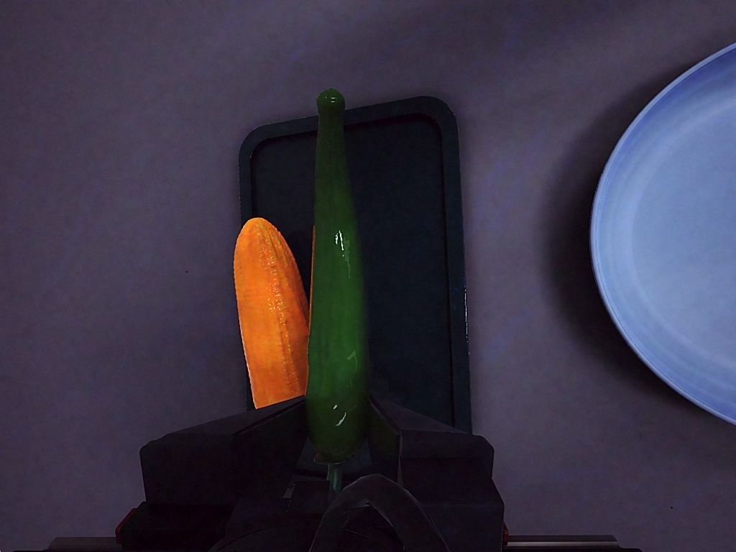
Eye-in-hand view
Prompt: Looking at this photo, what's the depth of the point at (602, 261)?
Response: I'd estimate 182 millimetres.

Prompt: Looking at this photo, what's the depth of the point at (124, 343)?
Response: I'd estimate 288 millimetres.

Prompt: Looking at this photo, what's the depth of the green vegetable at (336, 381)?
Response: I'd estimate 145 millimetres.

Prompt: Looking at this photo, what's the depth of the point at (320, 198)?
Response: I'd estimate 153 millimetres.

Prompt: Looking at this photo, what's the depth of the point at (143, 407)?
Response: I'd estimate 282 millimetres.

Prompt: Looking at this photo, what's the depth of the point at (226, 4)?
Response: I'd estimate 263 millimetres.

